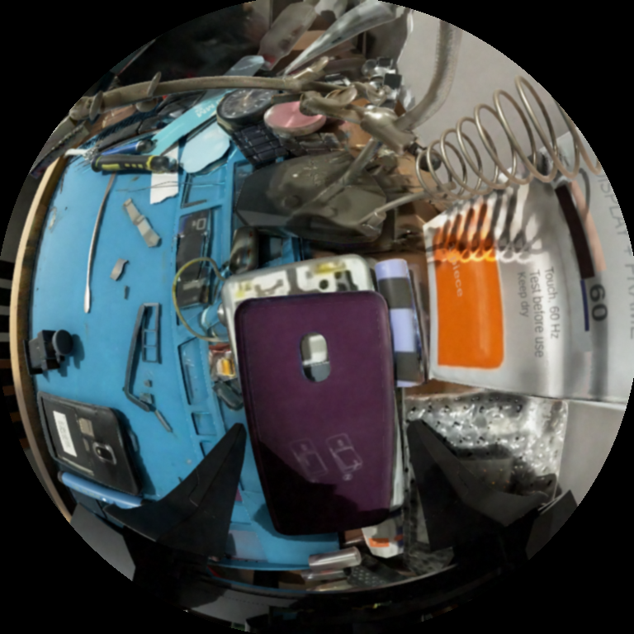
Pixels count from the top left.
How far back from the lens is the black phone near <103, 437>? 9.1cm
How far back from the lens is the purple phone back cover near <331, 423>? 10.0cm
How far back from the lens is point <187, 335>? 11.4cm
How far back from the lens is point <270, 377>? 10.0cm
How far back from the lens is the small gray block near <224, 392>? 11.1cm
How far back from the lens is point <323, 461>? 9.9cm
